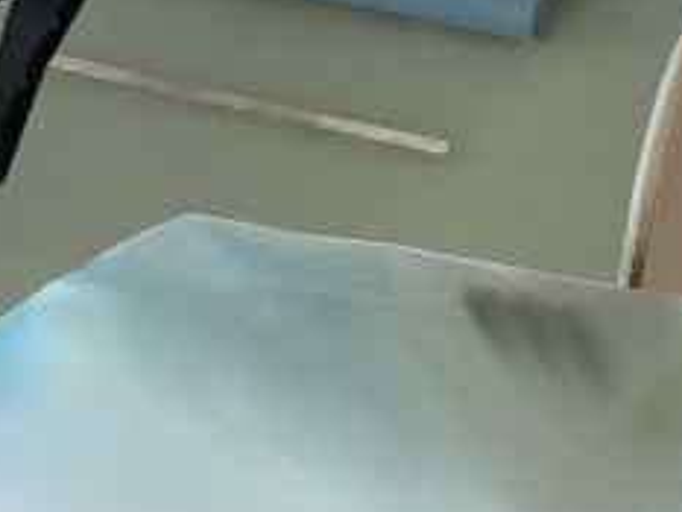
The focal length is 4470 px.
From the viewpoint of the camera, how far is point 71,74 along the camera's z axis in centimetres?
134.2

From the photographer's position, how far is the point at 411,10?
1.374 metres

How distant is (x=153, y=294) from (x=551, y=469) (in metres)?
0.076

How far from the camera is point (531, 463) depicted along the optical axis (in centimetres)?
74.8

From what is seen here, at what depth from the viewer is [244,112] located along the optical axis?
1332mm

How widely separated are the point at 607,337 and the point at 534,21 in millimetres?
596

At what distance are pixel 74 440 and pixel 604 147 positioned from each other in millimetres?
600

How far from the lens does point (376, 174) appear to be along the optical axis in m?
1.311

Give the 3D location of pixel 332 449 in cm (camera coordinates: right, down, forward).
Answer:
(-0.1, 3.2, 74.2)

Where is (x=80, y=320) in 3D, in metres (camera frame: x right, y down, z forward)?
(-0.044, 0.011, 0.758)

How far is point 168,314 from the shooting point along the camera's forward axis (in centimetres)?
76.3

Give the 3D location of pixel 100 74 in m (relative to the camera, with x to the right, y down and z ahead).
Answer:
(-0.072, -0.054, 1.338)

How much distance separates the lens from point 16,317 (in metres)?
0.759

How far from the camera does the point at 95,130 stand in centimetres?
132.0

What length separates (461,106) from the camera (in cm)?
134.0

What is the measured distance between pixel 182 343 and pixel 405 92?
0.592 m

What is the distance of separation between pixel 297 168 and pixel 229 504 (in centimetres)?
58.0
